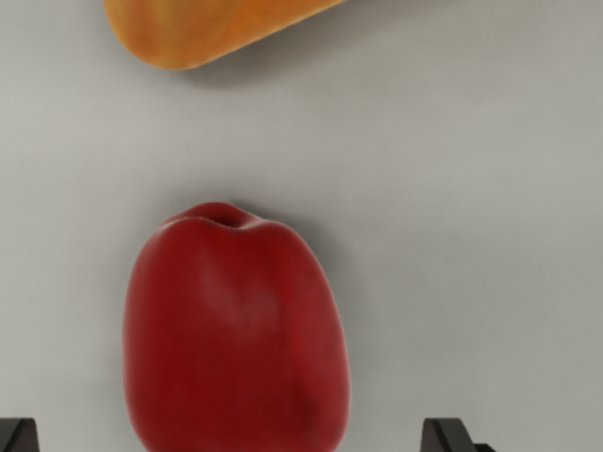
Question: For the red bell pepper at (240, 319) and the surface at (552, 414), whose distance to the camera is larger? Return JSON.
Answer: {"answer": "surface at (552, 414)"}

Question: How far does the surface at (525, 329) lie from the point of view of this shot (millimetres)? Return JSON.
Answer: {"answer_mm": 212}

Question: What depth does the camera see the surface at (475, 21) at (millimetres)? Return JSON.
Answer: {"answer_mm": 176}

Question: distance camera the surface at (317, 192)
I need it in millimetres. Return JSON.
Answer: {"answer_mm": 188}

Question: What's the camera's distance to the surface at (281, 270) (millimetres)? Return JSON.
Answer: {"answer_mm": 141}

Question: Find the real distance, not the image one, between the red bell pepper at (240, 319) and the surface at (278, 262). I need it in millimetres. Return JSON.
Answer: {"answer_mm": 16}

